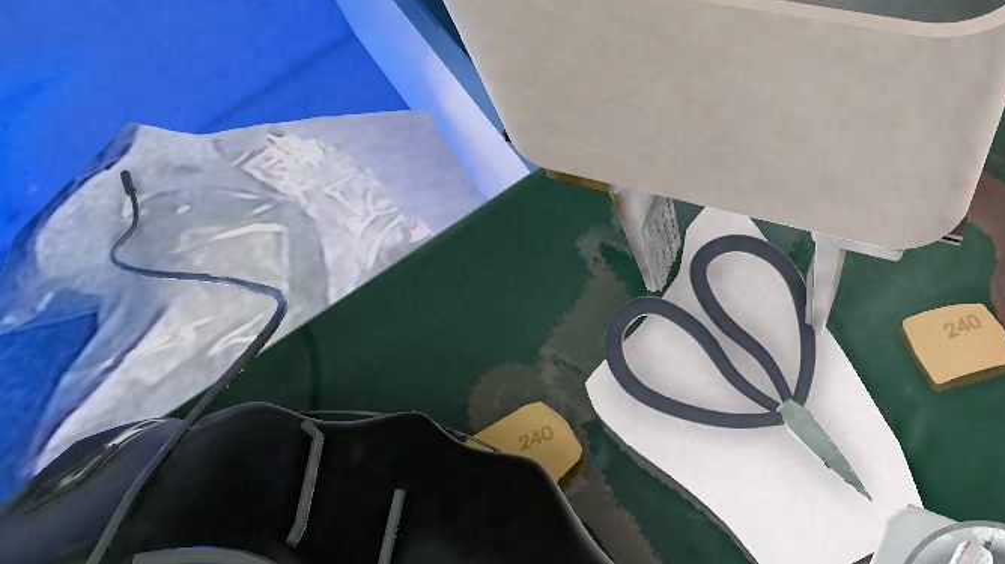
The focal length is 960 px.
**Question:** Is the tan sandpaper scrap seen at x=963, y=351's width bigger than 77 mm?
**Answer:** No.

